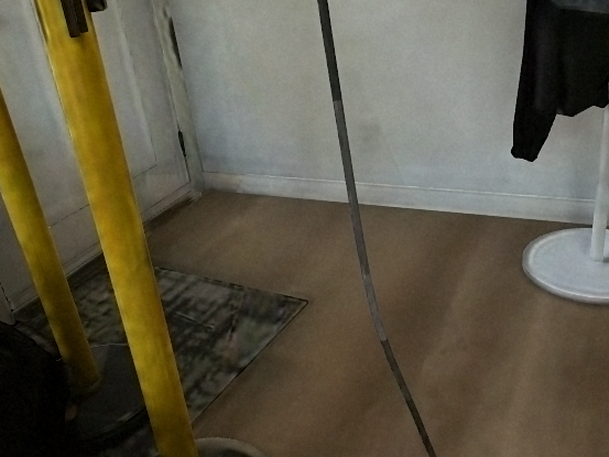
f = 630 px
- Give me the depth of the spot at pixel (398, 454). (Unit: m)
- approximately 1.25 meters
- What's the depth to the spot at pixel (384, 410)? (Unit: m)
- approximately 1.37 meters
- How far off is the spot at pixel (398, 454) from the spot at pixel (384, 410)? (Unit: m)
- approximately 0.13 meters
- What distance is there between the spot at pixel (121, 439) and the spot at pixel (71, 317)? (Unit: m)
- approximately 0.29 meters
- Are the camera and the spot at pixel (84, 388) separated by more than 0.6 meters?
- yes
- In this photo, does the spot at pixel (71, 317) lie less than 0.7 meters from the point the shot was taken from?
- no
